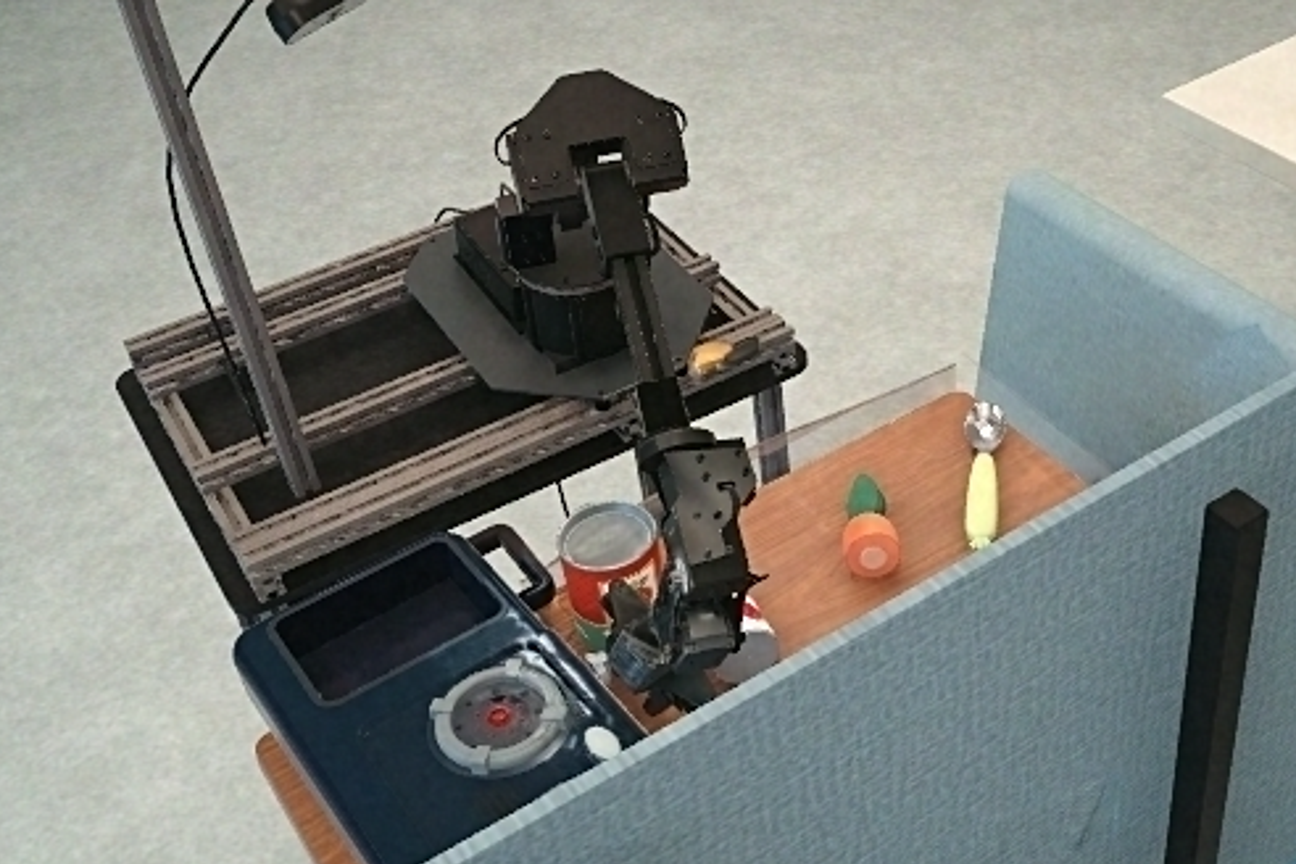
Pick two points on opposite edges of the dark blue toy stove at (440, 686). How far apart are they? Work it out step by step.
Actual size ≈ 17.8 cm
Edge pixels: (295, 768), (546, 627)
Size in pixels = √((546 - 295)² + (768 - 627)²) = 288 px
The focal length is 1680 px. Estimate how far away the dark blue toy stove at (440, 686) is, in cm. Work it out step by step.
Distance from the camera = focal length × actual size / size in pixels = 1680 × 17.8 / 288 = 103.8 cm
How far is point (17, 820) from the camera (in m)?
1.966
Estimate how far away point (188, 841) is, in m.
1.918
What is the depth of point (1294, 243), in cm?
261.3
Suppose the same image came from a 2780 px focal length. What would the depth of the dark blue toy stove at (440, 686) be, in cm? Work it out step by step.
Distance from the camera = focal length × actual size / size in pixels = 2780 × 17.8 / 288 = 171.8 cm
